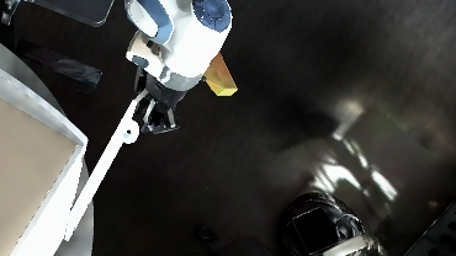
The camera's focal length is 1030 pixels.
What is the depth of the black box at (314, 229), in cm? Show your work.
Physical size ≈ 11.9 cm
Edges: (307, 211), (323, 248)
Size in the image = √((323 − 307)² + (248 − 211)²) = 40 px
Distance = focal length × physical size / size in the image = 1030 × 11.9 / 40 = 306.4 cm
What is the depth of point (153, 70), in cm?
170.9
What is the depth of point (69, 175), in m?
1.50
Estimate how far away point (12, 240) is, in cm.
141.7
